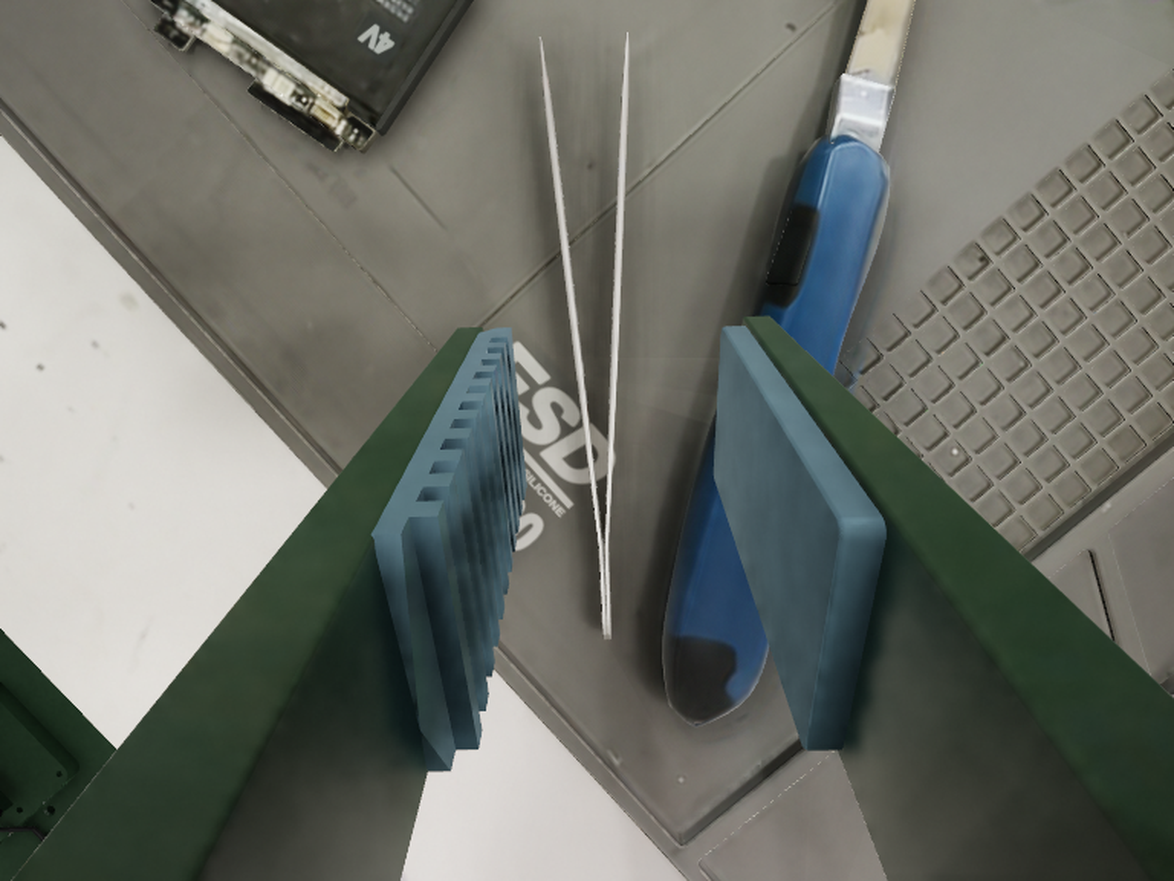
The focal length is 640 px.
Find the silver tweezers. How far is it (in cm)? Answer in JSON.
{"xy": [564, 240], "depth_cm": 13.9}
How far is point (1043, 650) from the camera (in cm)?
3.1
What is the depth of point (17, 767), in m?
0.661
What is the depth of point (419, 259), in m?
0.148
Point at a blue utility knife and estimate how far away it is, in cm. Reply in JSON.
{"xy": [839, 214], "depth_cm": 13.1}
